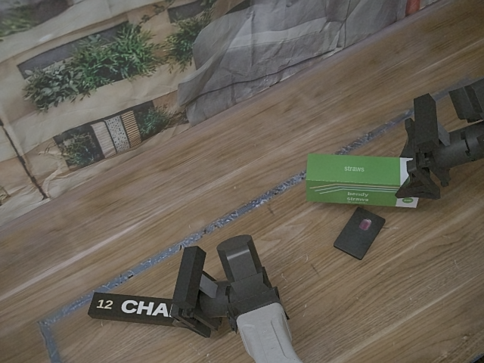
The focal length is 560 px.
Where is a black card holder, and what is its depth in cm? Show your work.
Pixel: (369, 224)
Endpoints: (346, 224), (373, 241)
Size in the image = √((373 - 346)² + (241 - 224)²) = 32 px
True size ≈ 6.2 cm
Distance = focal length · true size / size in the image = 560 · 6.2 / 32 = 108.5 cm
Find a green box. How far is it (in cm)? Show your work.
Pixel: (339, 184)
Endpoints: (361, 204), (364, 155)
Size in the image = √((364 - 361)² + (204 - 155)²) = 49 px
True size ≈ 9.1 cm
Distance = focal length · true size / size in the image = 560 · 9.1 / 49 = 104.0 cm
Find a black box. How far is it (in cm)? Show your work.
Pixel: (128, 305)
Endpoints: (131, 322), (133, 295)
Size in the image = √((133 - 131)² + (322 - 295)²) = 27 px
True size ≈ 4.6 cm
Distance = focal length · true size / size in the image = 560 · 4.6 / 27 = 95.4 cm
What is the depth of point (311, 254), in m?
1.085
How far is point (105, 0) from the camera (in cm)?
97.4
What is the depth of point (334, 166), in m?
1.008
